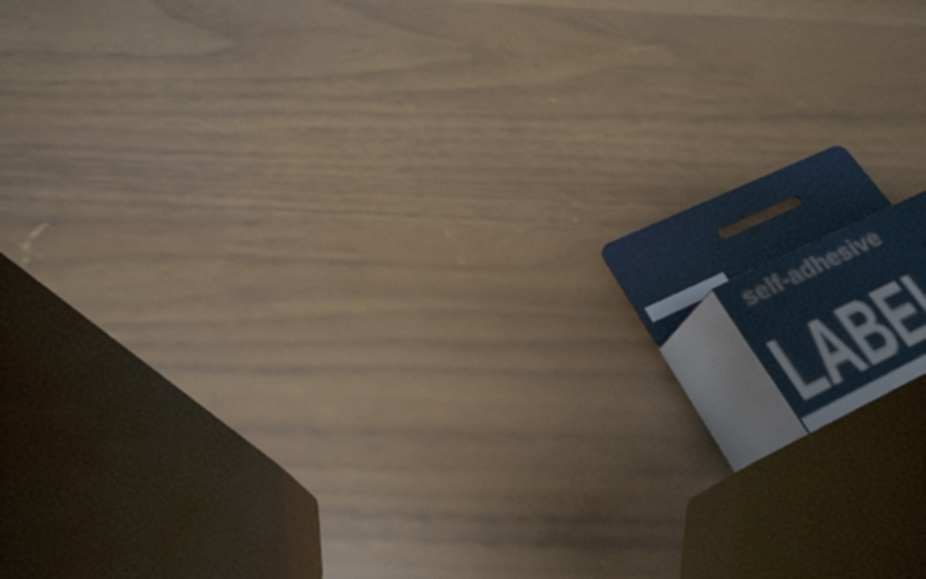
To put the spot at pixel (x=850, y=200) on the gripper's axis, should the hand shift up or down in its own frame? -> up
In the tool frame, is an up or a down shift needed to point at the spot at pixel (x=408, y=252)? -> up
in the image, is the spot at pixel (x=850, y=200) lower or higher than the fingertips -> higher
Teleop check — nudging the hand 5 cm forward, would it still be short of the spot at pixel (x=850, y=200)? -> yes
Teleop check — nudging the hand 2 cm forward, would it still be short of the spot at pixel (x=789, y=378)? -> yes
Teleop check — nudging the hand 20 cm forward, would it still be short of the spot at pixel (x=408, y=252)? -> no
